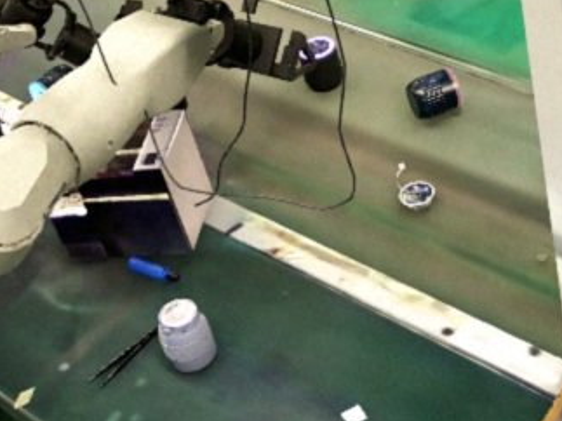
In this image, which is closer: point (367,32) or point (270,414)?
1: point (270,414) 2: point (367,32)
1
I'd like the distance from the camera to point (89,387).
1: 5.0 feet 2: 3.1 feet 3: 8.1 feet
1
How far away from the viewer does point (498,320) sit?
1: 2.9 feet 2: 4.8 feet
2
Give an estimate of the distance between point (100,244) and point (89,387).
1: 0.8 feet 2: 0.5 feet
1
Which lies at a shorter distance from the camera: point (514,26) or point (448,383)?
1: point (514,26) 2: point (448,383)
2
Estimate the camera's range to point (100,244).
1: 14.9 feet 2: 5.6 feet 3: 24.5 feet 4: 9.1 feet
2
Point (514,26) from point (448,383), distance?
1: 3.3 feet 2: 1.6 feet 3: 2.3 feet
3
